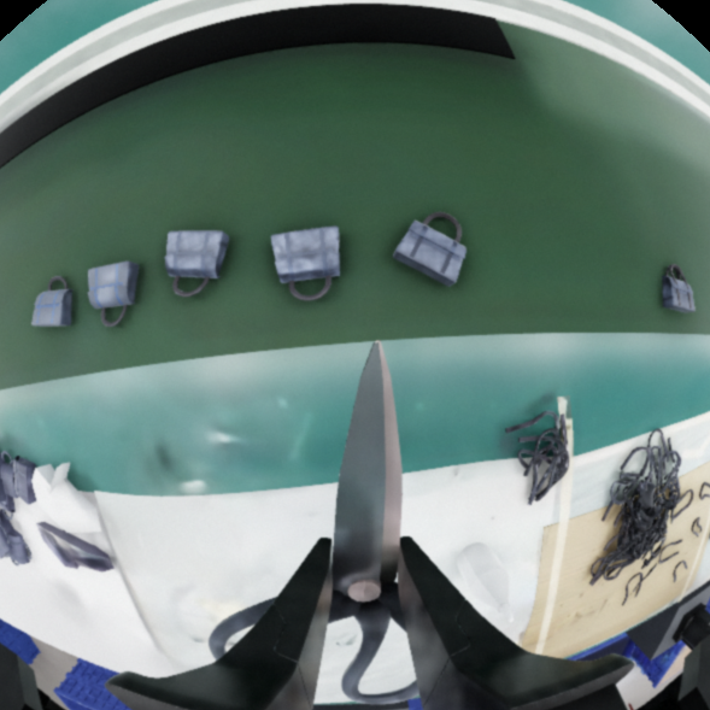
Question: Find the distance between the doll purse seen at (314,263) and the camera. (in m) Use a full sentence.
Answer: The picture puts the doll purse seen at (314,263) at a depth of 0.221m.

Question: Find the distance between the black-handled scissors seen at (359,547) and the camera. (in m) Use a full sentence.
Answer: The picture puts the black-handled scissors seen at (359,547) at a depth of 0.090m.

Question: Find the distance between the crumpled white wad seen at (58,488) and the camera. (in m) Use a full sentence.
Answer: The picture puts the crumpled white wad seen at (58,488) at a depth of 0.218m.

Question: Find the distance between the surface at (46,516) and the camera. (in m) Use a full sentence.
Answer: The picture puts the surface at (46,516) at a depth of 0.233m.

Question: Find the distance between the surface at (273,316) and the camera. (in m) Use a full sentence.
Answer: The picture puts the surface at (273,316) at a depth of 0.237m.

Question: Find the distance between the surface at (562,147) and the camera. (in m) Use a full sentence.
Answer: The picture puts the surface at (562,147) at a depth of 0.240m.

